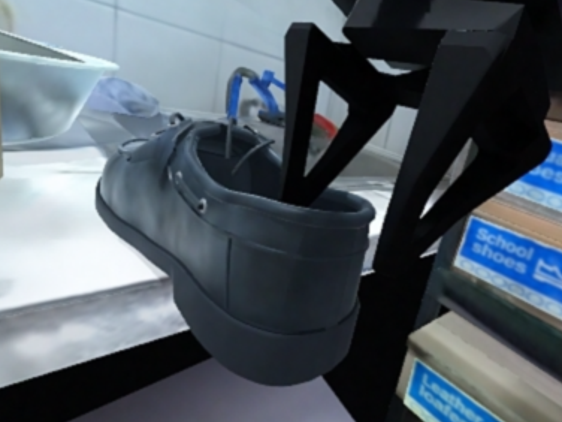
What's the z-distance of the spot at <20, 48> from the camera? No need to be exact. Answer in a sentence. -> From the viewpoint of this photo, the spot at <20, 48> is 0.37m away.
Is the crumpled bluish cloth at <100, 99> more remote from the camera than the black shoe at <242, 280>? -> Yes
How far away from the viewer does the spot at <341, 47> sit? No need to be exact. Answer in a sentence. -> The estimated depth of the spot at <341, 47> from the camera is 0.15m.
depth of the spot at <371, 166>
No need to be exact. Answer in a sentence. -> The spot at <371, 166> sits 0.78m from the camera.
